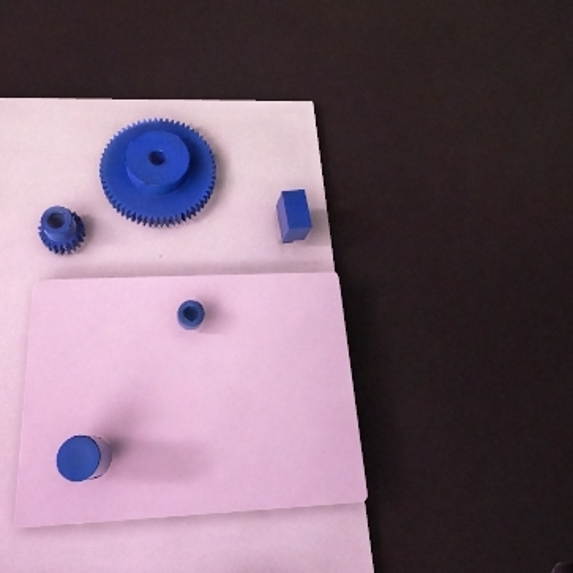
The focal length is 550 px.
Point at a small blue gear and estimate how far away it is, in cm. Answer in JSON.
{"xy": [65, 228], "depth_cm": 26.5}
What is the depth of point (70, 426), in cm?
23.9
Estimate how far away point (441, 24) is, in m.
0.375
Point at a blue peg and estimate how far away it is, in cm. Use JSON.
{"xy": [82, 461], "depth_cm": 20.2}
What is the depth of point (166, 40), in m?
0.346
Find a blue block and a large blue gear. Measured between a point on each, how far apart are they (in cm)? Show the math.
Blue block: at (295, 226), depth ≈ 27.2 cm
Large blue gear: at (155, 188), depth ≈ 28.1 cm
Offset across the image ≈ 7.4 cm
Depth offset = 28.1 − 27.2 = 0.9 cm
Distance = √(offset across the image² + depth offset²) = √(7.4² + 0.9²) = 7.5 cm
